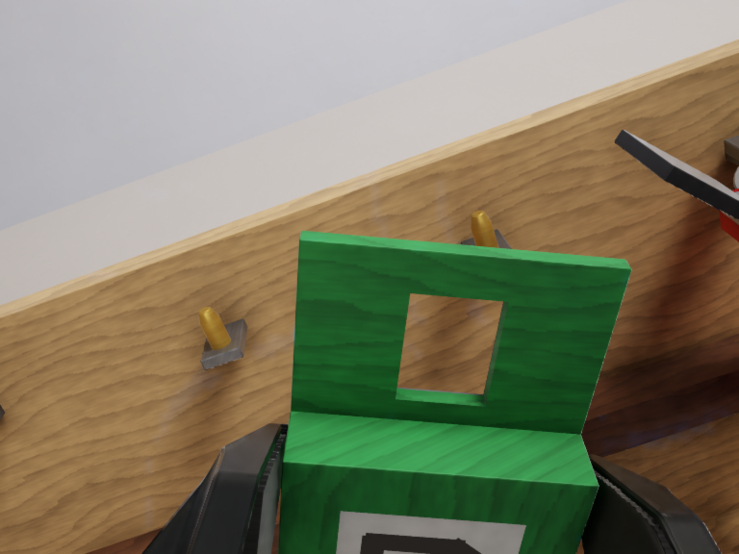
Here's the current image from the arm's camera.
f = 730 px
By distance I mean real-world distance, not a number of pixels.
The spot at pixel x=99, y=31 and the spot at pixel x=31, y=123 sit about twenty-one centimetres from each other.
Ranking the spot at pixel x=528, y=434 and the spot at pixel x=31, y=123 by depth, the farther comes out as the spot at pixel x=31, y=123.
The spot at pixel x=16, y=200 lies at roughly one hundred thirty-nine centimetres from the camera.
